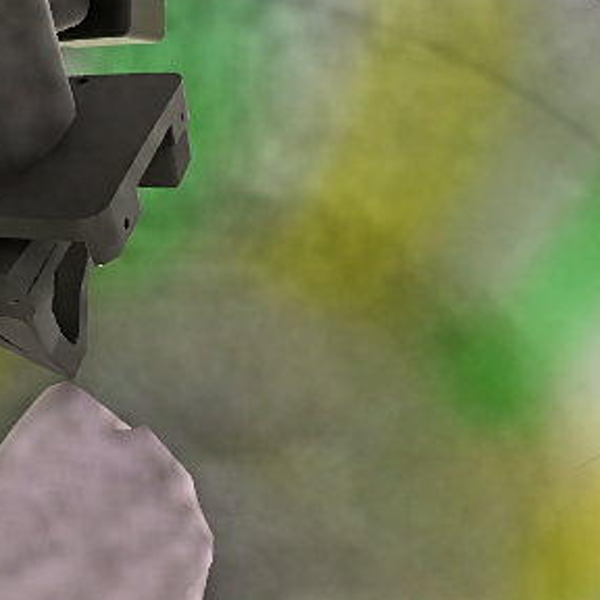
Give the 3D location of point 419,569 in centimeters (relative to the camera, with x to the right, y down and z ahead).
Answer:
(5.3, 11.3, 22.9)

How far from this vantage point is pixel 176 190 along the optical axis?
11.84 inches

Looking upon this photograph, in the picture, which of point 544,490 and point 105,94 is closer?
point 105,94

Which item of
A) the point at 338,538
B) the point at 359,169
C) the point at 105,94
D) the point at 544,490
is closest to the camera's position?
the point at 105,94

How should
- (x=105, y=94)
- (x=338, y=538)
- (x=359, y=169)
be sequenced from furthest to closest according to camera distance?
(x=359, y=169), (x=338, y=538), (x=105, y=94)

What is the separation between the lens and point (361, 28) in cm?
27.0

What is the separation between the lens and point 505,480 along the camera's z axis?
0.877ft

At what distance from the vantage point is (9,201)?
4.49 inches

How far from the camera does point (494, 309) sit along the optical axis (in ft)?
0.994

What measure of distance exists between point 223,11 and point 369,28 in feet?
0.236

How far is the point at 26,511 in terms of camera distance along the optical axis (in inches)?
6.49

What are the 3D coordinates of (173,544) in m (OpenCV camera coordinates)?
(-0.037, 0.075, 0.166)

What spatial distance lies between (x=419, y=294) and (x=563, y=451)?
0.113 m

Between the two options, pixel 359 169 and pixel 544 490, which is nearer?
pixel 544 490

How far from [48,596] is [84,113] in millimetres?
140

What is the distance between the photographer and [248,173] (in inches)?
12.14

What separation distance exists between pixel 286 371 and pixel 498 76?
180 mm

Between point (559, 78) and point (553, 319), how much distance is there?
12.0 cm

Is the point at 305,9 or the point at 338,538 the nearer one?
the point at 338,538

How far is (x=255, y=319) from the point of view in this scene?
0.287 m

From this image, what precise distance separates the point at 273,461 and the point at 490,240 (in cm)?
15.9

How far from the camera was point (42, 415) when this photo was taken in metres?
0.191

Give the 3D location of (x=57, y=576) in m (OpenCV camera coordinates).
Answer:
(-0.072, 0.085, 0.155)
